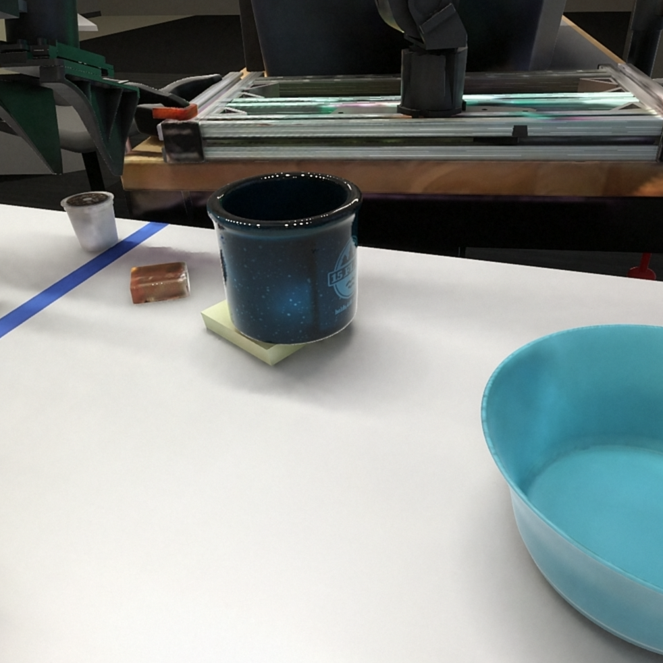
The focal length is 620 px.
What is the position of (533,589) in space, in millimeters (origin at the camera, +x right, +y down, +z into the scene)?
(91, 116, 278)

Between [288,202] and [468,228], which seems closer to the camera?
[288,202]

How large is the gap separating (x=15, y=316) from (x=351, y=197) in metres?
0.299

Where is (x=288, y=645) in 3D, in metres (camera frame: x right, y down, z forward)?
(-0.018, 0.133, 0.260)

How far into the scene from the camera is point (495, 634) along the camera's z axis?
26.1 cm

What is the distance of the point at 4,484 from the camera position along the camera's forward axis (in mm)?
344

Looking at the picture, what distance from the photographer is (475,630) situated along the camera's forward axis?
0.861ft

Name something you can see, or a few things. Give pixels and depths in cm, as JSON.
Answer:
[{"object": "small white cup", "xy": [97, 234], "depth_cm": 59.8}, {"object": "dark cup", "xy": [297, 262], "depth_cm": 38.8}]

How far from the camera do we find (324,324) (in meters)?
0.420

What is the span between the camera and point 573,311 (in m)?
0.478

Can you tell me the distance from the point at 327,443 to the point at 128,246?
0.356m

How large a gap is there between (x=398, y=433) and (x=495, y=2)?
0.598 metres

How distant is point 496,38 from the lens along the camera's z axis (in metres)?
0.755

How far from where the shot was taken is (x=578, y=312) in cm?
47.6

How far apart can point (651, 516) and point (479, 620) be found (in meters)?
0.105

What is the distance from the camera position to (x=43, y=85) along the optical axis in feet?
1.869

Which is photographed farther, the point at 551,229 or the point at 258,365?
the point at 551,229

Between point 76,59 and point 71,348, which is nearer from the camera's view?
point 71,348
